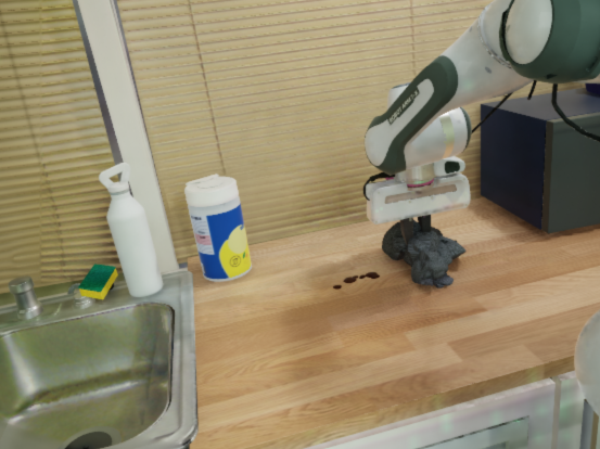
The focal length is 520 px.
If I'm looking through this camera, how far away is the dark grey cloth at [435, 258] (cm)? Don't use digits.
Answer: Ninety-six centimetres
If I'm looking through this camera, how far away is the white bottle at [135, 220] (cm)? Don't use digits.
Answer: One hundred two centimetres
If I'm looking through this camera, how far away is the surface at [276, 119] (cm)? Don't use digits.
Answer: One hundred twenty centimetres
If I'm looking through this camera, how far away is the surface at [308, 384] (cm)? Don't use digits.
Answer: Seventy-five centimetres
